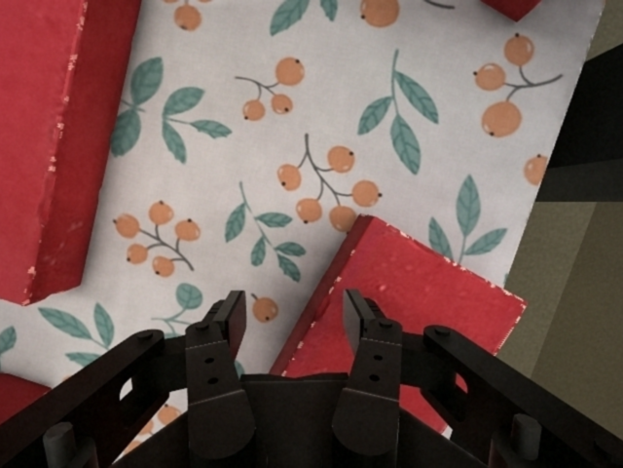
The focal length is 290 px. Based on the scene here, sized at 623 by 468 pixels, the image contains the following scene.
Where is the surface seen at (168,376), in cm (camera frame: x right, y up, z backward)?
(-5.0, -4.9, -9.8)

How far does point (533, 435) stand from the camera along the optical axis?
65 millimetres

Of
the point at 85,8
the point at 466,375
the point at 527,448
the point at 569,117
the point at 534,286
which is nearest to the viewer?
the point at 527,448

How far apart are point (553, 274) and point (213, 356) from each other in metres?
1.226

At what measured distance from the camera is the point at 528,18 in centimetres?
21.8

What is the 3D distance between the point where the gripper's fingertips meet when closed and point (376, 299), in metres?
0.061

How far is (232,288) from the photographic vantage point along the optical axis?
0.234 metres

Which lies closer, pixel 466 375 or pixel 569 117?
pixel 466 375

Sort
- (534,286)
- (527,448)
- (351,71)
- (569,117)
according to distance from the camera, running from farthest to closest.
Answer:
(534,286)
(569,117)
(351,71)
(527,448)

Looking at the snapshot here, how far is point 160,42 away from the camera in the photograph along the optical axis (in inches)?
8.35

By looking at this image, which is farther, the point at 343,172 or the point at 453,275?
the point at 343,172

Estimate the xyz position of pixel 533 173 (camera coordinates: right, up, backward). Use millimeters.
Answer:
(168, 46, -230)

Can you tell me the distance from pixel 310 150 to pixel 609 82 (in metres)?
0.369

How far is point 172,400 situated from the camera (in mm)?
243

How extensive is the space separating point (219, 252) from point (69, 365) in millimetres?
164

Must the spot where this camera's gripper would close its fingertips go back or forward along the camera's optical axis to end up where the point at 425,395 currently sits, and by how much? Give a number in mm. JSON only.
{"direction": "back", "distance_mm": 45}

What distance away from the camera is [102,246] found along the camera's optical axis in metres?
0.227

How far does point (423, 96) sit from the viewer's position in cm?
22.1

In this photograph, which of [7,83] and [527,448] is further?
[7,83]

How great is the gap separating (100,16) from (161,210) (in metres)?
0.128

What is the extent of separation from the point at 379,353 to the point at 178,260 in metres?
0.195

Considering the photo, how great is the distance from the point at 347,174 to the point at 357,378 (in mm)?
176

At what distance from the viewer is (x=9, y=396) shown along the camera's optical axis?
21.6 cm

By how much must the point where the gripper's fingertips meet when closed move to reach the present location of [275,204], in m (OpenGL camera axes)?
(-0.020, 0.063, -0.077)

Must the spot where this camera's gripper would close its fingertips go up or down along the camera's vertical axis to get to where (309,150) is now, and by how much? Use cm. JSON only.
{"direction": "up", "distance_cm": 10.4}

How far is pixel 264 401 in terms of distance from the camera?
0.072m

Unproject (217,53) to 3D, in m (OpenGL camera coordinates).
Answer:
(-0.071, 0.135, -0.213)
